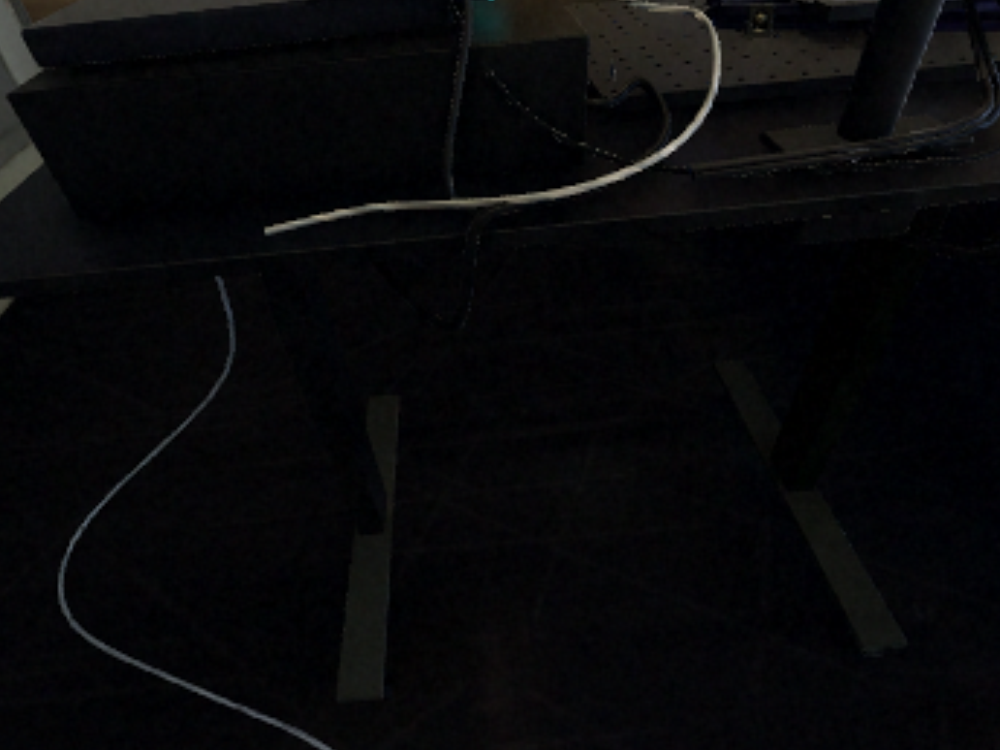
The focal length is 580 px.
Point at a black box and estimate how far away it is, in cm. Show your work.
Location: (315, 146)
Edge pixels: (232, 49), (249, 200)
Apparent size = √((249 − 232)² + (200 − 49)²) = 152 px
True size ≈ 9.7 cm
Depth = focal length × true size / apparent size = 580 × 9.7 / 152 = 37.0 cm
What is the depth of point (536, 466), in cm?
126.2
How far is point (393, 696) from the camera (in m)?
0.943
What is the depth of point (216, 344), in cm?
165.4
